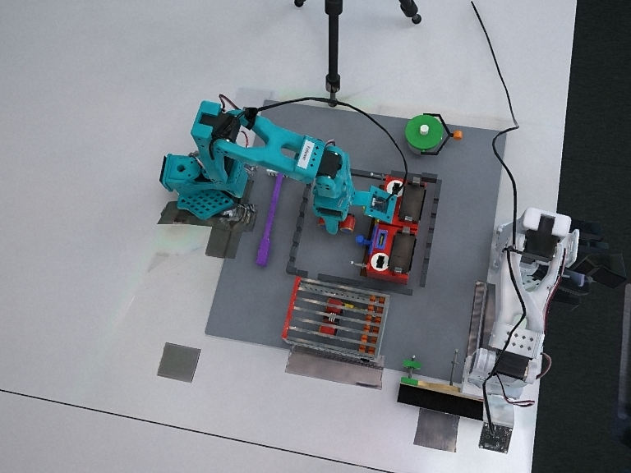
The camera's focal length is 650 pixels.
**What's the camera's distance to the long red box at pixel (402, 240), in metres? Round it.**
approximately 0.95 m

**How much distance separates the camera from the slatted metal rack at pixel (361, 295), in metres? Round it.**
approximately 0.95 m

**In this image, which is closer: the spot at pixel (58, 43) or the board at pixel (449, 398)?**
the board at pixel (449, 398)

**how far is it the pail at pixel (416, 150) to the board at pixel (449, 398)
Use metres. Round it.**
approximately 0.38 m

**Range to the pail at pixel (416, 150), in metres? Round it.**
approximately 1.02 m

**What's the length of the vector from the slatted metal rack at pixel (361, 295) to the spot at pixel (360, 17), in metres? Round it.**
approximately 0.49 m

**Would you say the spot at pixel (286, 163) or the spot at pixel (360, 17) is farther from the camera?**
the spot at pixel (360, 17)

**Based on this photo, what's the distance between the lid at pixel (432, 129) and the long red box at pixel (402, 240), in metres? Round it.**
approximately 0.19 m

